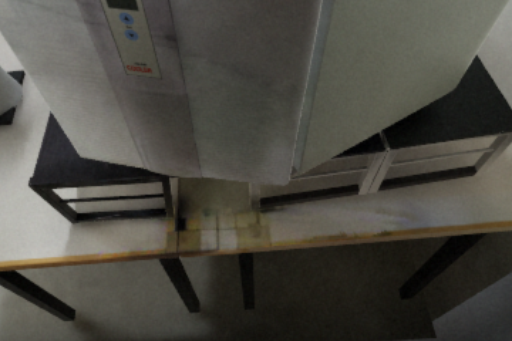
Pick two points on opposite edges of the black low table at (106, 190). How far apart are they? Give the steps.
Real size ≈ 24.9 cm
Edges: (38, 155), (159, 217)
Apparent size = √((159 − 38)² + (217 − 155)²) = 136 px
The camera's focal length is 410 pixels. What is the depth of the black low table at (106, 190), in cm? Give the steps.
Distance = focal length × real size ÷ apparent size = 410 × 24.9 ÷ 136 = 75.1 cm
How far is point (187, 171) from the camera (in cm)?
61.9
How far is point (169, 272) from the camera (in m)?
1.059
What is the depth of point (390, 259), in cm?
150.4
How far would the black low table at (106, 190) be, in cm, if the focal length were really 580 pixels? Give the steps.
Distance = focal length × real size ÷ apparent size = 580 × 24.9 ÷ 136 = 106.2 cm
